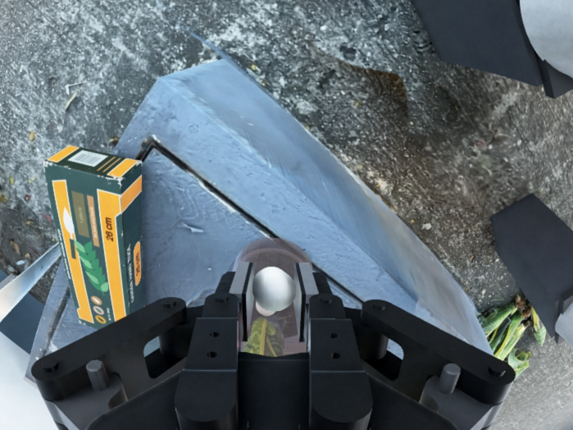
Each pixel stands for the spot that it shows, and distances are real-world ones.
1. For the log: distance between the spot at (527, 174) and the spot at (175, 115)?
About 787 mm.
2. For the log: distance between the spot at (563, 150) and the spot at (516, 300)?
About 520 mm.
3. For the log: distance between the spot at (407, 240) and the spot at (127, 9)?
About 725 mm.
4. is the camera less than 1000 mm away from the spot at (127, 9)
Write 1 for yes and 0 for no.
1
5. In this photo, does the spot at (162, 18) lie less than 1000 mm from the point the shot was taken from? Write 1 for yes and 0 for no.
1
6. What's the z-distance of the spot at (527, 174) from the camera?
About 643 mm.
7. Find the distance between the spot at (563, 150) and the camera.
About 602 mm.
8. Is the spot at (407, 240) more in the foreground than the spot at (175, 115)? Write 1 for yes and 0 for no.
0
